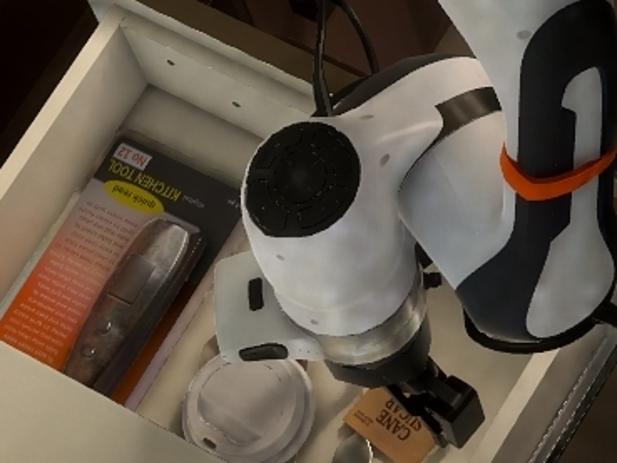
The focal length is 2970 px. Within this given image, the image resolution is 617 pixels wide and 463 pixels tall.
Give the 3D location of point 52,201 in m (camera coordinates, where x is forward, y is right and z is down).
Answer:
(2.078, -0.179, -0.021)

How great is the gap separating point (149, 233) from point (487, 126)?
0.422m

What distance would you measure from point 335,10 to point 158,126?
19.20 inches

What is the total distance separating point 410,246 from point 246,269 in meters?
0.112

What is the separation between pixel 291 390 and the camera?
1.974 m

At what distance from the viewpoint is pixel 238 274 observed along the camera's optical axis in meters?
1.816

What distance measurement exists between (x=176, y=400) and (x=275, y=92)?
22.0cm

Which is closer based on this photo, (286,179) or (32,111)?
(286,179)

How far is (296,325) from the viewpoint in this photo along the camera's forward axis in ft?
5.831

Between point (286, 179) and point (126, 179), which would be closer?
point (286, 179)

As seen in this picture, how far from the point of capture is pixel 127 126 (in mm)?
2117

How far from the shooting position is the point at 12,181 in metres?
2.015

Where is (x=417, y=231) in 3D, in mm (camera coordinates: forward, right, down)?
(1710, 63, 0)

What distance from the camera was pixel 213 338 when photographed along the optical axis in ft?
6.653

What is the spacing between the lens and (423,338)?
1840 mm

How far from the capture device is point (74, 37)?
2206mm
